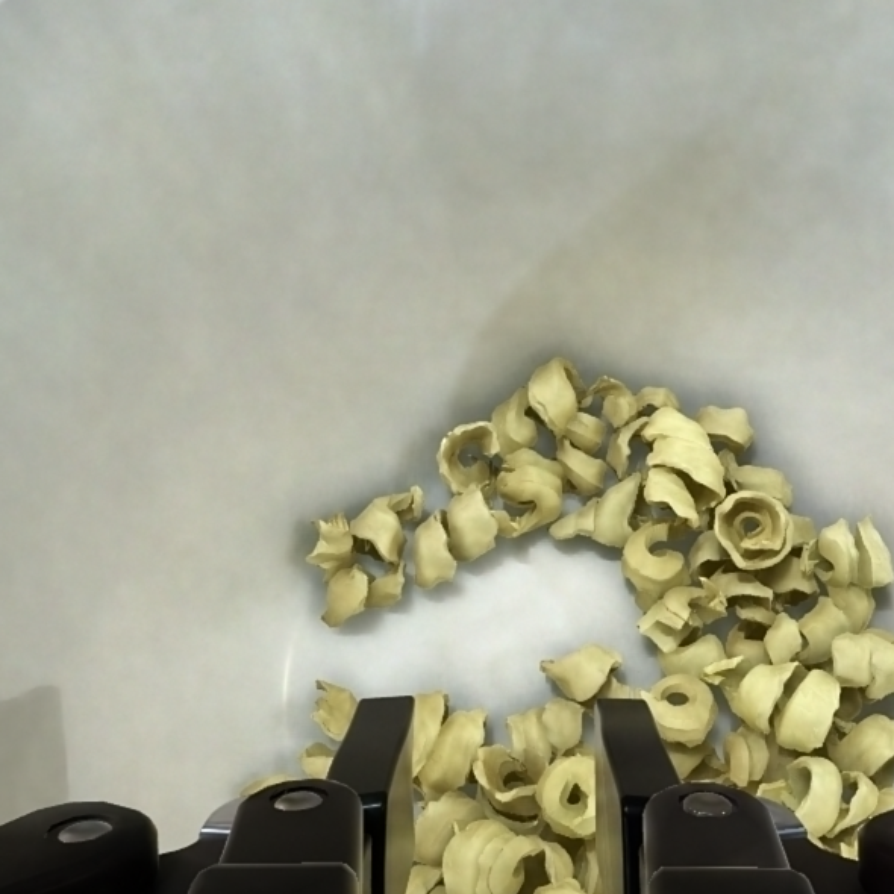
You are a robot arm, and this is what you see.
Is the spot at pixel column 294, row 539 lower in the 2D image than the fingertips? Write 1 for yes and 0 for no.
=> 0.
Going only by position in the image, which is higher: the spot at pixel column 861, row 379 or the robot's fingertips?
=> The spot at pixel column 861, row 379.
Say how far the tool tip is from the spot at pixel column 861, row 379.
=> About 164 mm.
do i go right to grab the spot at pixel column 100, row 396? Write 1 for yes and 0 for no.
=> 0
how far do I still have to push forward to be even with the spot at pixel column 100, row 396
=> Approx. 64 mm.
